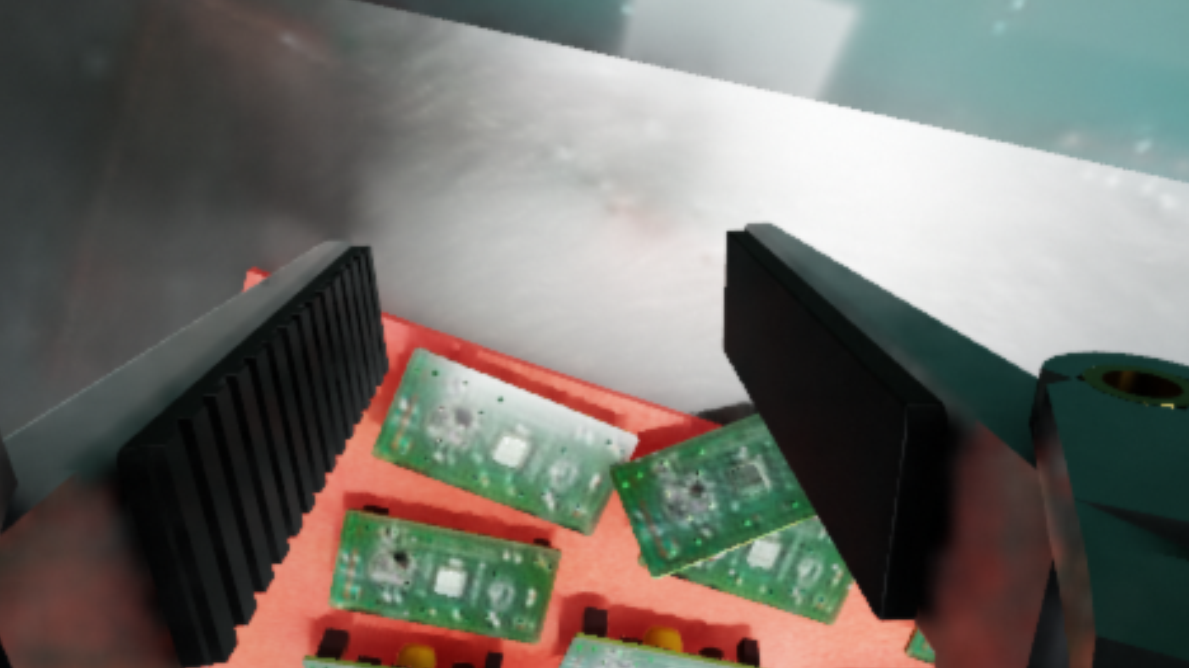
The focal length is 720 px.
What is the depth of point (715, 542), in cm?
16.1
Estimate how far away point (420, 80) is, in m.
0.15
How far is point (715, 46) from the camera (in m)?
0.15
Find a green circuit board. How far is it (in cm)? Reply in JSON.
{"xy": [483, 587], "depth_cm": 19.2}
